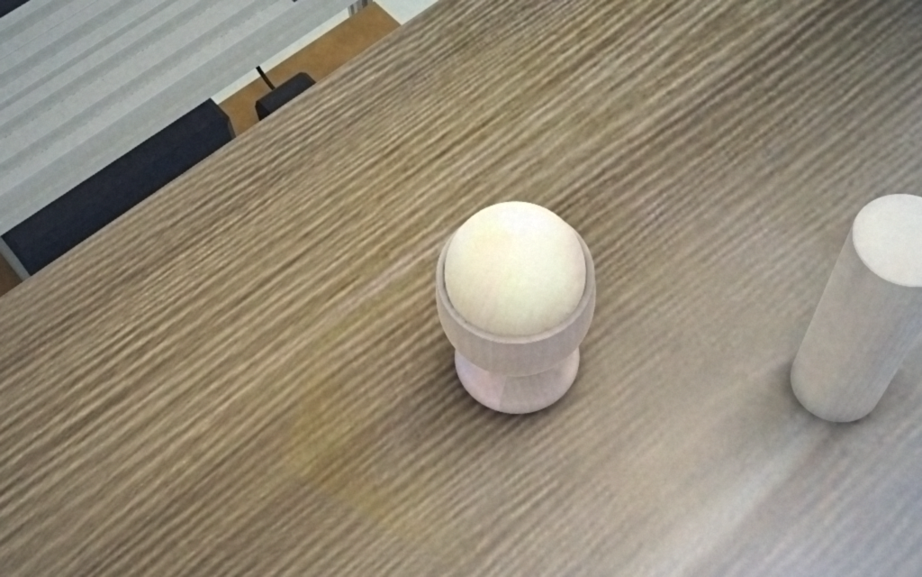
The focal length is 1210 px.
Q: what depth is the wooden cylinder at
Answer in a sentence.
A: From the viewpoint of this photo, the wooden cylinder is 328 mm away.
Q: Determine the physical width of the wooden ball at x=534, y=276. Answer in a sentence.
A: To fit around the wooden ball at x=534, y=276, the fingers should spread 41 mm.
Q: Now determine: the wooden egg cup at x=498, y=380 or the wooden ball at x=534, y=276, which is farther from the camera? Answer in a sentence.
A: Comparing the wooden ball at x=534, y=276 and the wooden egg cup at x=498, y=380, the more distant object is the wooden egg cup.
